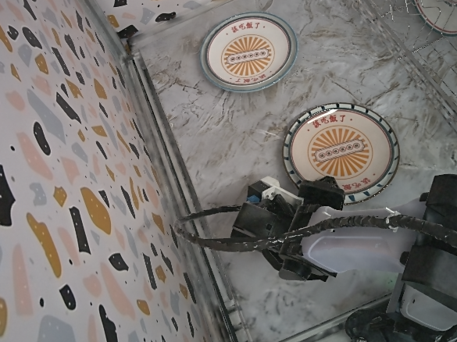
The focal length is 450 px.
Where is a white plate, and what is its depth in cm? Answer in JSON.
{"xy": [361, 167], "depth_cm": 77.9}
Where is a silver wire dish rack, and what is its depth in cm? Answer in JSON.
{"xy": [416, 62], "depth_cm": 75.1}
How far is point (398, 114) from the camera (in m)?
0.834
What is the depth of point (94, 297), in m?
0.425
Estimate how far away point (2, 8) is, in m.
0.520
